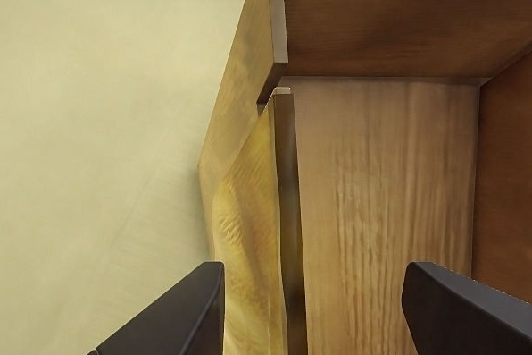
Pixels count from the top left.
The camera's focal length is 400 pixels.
Are the gripper fingertips closer than 5.6 centimeters to the spot at pixel [393, 67]?
No
What's the vertical misalignment between the gripper heading and the spot at pixel [346, 134], seen in the wrist cam? Reply in plain English.
1.8 centimeters up.
The spot at pixel [346, 134] sideways from the fingers: how far? Reply in plain English.
Around 2.2 centimeters to the right.
Quick sanity check: is the spot at pixel [72, 200] closer than 7 centimeters to the end effector tips?
No
How far is it, along the gripper's heading, from the fingertips to the spot at pixel [346, 134]? Reply in plain English.
About 7.0 centimeters.
